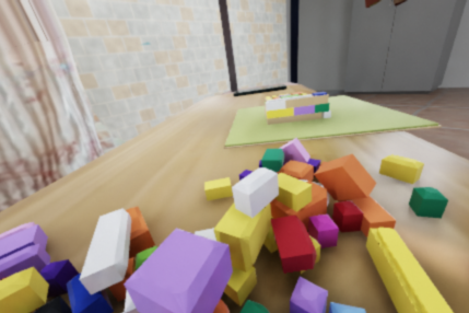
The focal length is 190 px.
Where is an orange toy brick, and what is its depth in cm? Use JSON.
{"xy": [354, 180], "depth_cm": 7.6}
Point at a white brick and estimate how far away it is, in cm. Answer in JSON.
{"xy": [101, 270], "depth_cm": 5.9}
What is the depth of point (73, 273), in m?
0.079
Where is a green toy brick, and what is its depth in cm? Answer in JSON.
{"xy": [429, 200], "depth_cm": 7.8}
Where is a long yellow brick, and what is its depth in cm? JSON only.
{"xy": [389, 256], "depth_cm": 5.8}
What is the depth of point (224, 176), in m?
0.140
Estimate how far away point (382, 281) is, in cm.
6.2
